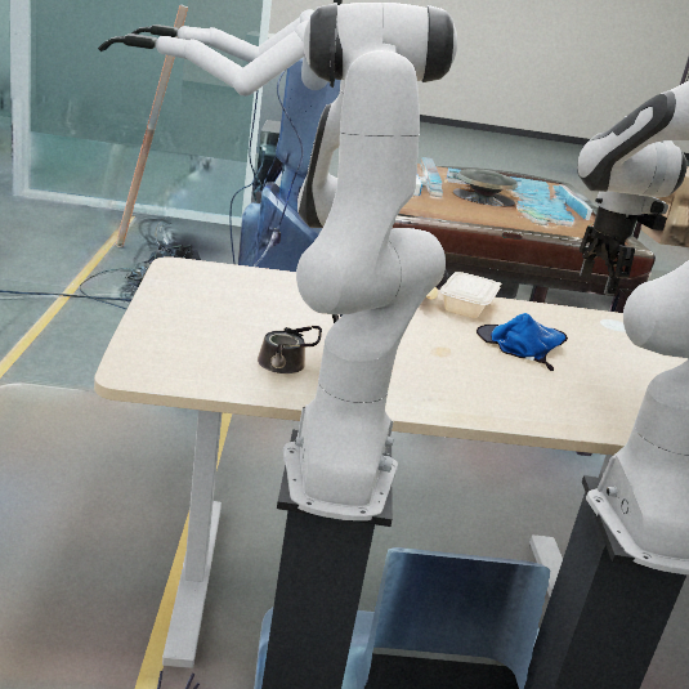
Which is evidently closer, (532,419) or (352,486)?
(352,486)

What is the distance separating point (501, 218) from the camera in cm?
274.2

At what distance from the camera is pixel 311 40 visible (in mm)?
1101

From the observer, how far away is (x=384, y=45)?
3.553 feet

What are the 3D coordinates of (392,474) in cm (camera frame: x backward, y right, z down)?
(-127.2, 7.6, 20.7)

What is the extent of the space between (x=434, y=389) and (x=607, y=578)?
47.7 cm

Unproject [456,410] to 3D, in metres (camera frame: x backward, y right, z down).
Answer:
(-1.525, 0.214, 0.125)

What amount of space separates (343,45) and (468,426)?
0.723 m

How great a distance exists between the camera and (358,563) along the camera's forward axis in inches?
51.31

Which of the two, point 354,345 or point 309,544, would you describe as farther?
point 309,544

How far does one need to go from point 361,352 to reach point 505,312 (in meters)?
0.948

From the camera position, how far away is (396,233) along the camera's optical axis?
45.39 inches

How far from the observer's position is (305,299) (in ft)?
3.593

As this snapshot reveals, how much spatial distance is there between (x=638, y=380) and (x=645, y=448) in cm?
58.4

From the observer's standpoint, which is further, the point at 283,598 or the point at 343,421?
the point at 283,598

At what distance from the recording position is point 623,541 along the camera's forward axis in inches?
47.55

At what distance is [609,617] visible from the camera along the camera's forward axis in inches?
52.10
